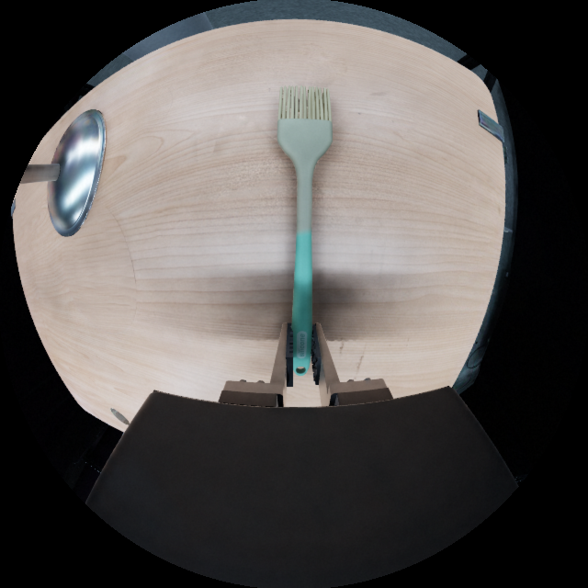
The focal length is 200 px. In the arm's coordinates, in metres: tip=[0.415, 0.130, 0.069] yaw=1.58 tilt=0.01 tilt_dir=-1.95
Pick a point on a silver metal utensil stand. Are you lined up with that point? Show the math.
Silver metal utensil stand: at (85, 199)
Spot straight below the gripper: (301, 330)
Offset right in the picture ≈ -0.205 m
Offset up in the picture ≈ 0.128 m
Picture right, in the arm's axes = (cos(yaw), sin(yaw)) = (cos(1.58), sin(1.58)) = (-0.009, 1.000)
Picture up, in the arm's axes = (-sin(yaw), cos(yaw)) = (-1.000, -0.009)
Move = offset right · picture right + offset up · picture up = -0.205 · (-0.009, 1.000) + 0.128 · (-1.000, -0.009) = (-0.126, -0.206) m
Target = tip + move = (0.415, 0.130) + (-0.126, -0.206) = (0.289, -0.076) m
Distance to move = √((-0.126)² + (-0.206)²) = 0.241 m
Lined up (within 0.02 m)? 0.241 ≥ 0.02, so no
